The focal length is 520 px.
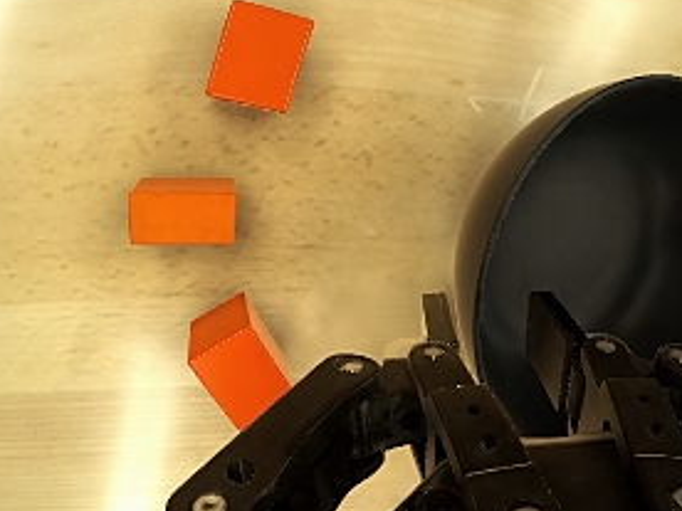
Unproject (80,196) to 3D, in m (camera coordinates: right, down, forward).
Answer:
(-0.102, -0.025, 0.185)

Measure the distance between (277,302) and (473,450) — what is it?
5.87 inches

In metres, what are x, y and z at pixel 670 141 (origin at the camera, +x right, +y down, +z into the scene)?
(0.155, -0.060, 0.209)

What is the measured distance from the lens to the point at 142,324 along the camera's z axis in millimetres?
205

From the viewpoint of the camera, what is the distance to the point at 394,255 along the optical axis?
223 millimetres

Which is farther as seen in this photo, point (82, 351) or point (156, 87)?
point (82, 351)

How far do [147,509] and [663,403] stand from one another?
0.243 metres

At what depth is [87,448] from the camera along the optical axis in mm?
213

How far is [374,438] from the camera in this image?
0.109 m

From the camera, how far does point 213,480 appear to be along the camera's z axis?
77 mm

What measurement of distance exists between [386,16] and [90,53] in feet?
0.376

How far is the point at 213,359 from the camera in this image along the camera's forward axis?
0.582ft

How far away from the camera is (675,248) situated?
0.238 metres

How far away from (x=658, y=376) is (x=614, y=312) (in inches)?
6.58

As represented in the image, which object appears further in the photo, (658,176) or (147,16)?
(658,176)

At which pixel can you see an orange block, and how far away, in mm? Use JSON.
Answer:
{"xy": [208, 218], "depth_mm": 172}

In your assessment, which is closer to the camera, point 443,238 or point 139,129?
point 139,129

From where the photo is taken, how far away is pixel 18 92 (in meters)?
0.167
